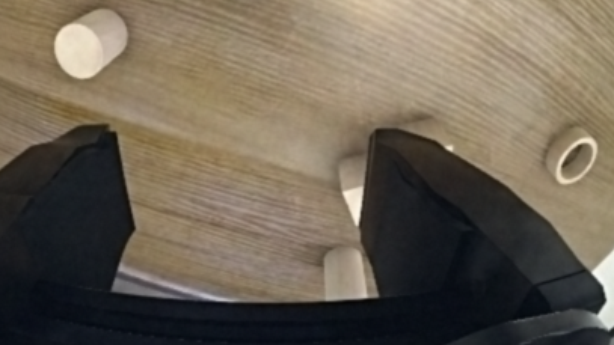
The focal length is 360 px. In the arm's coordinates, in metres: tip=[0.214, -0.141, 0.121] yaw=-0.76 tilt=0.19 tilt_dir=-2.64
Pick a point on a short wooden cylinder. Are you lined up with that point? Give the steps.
Short wooden cylinder: pixel (82, 47)
Where the gripper would land: (273, 28)
Offset right in the picture ≈ -0.089 m
Offset up in the picture ≈ 0.002 m
Picture right, in the arm's axes = (cos(yaw), sin(yaw)) = (cos(-0.76), sin(-0.76)) = (0.725, -0.689)
Picture up, in the arm's axes = (-sin(yaw), cos(yaw)) = (0.689, 0.725)
Move = offset right × picture right + offset up × picture up = -0.089 × (0.725, -0.689) + 0.002 × (0.689, 0.725) = (-0.063, 0.063) m
Goal = tip + move = (0.214, -0.141) + (-0.063, 0.063) = (0.151, -0.078) m
Distance to move = √((-0.063)² + 0.063²) = 0.089 m
Lined up (within 0.02 m)? 0.089 ≥ 0.02, so no
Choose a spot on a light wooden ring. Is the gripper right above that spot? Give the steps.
Light wooden ring: pixel (571, 136)
Where the gripper would land: (273, 28)
Offset right in the picture ≈ 0.206 m
Offset up in the picture ≈ -0.053 m
Picture right, in the arm's axes = (cos(yaw), sin(yaw)) = (cos(-0.76), sin(-0.76)) = (0.725, -0.689)
Picture up, in the arm's axes = (-sin(yaw), cos(yaw)) = (0.689, 0.725)
Move = offset right × picture right + offset up × picture up = 0.206 × (0.725, -0.689) + (-0.053) × (0.689, 0.725) = (0.113, -0.180) m
Goal = tip + move = (0.214, -0.141) + (0.113, -0.180) = (0.327, -0.321) m
Distance to move = √(0.113² + (-0.180)²) = 0.213 m
Lined up (within 0.02 m)? 0.213 ≥ 0.02, so no
